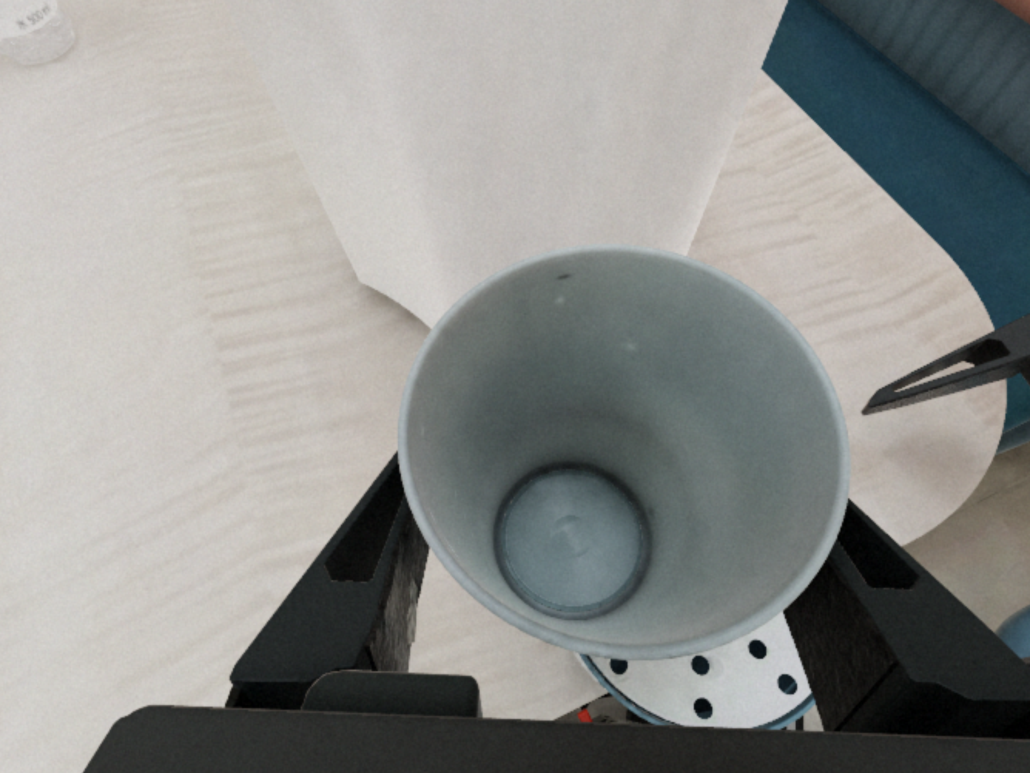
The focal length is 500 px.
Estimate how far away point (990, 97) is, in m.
0.785
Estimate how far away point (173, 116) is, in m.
0.400
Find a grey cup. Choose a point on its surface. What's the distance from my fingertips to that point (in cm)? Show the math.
Where the fingertips would meet: pixel (596, 446), depth ≈ 12.1 cm
Grey cup: pixel (602, 479), depth ≈ 19.0 cm
Ahead = object depth - fingertip depth = 19.0 - 12.1 = 6.9 cm
Right of the fingertips ≈ 1.4 cm
Down from the fingertips ≈ 1.5 cm
Straight-line distance = √(ahead² + right² + down²) = √(6.9² + 1.4² + 1.5²) = 7.2 cm
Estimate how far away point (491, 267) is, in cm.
19.8
